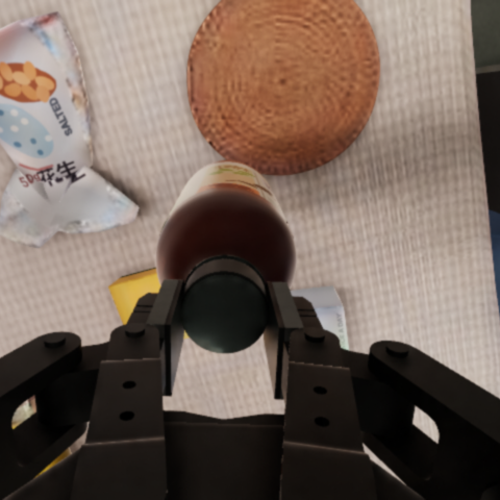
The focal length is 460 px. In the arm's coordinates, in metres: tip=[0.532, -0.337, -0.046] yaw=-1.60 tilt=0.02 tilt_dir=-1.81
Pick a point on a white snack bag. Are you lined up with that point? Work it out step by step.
White snack bag: at (36, 53)
Spot straight below the gripper: (223, 304)
Gap right in the picture: about -0.144 m
Gap up in the picture: about 0.103 m
Picture right, in the arm's axes = (cos(yaw), sin(yaw)) = (cos(-1.60), sin(-1.60)) = (-0.029, -1.000)
Picture up, in the arm's axes = (-sin(yaw), cos(yaw)) = (1.000, -0.029)
Move = gap right * picture right + gap up * picture up = -0.144 * (-0.029, -1.000) + 0.103 * (1.000, -0.029) = (0.107, 0.141) m
Target = tip + move = (0.532, -0.337) + (0.107, 0.141) = (0.639, -0.196) m
Distance to move = sqrt(0.107^2 + 0.141^2) = 0.177 m
Lined up (within 0.02 m)? 0.177 >= 0.02, so no
